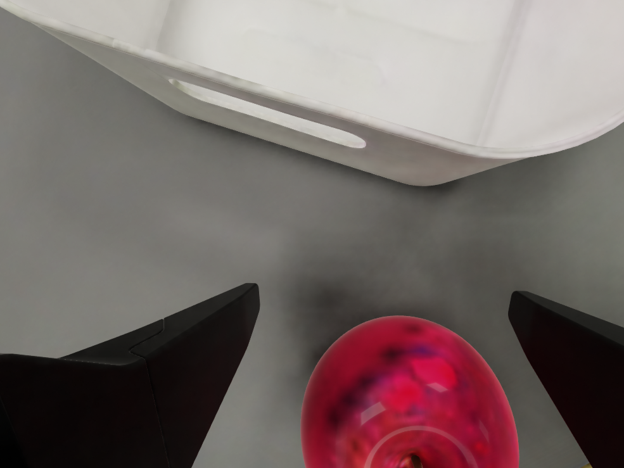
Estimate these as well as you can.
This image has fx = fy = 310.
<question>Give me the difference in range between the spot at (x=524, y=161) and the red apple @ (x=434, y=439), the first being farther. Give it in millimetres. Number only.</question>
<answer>60</answer>
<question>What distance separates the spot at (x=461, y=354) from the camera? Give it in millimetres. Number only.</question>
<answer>104</answer>
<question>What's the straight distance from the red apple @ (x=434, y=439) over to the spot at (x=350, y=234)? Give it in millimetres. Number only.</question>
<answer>97</answer>
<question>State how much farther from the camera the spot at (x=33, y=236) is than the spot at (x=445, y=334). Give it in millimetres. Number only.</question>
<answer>73</answer>
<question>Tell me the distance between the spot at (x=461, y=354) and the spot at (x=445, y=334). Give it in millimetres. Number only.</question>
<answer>10</answer>
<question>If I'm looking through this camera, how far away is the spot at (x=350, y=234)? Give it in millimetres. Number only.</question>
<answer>164</answer>
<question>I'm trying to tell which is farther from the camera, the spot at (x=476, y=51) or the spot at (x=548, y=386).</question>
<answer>spot at (x=476, y=51)</answer>
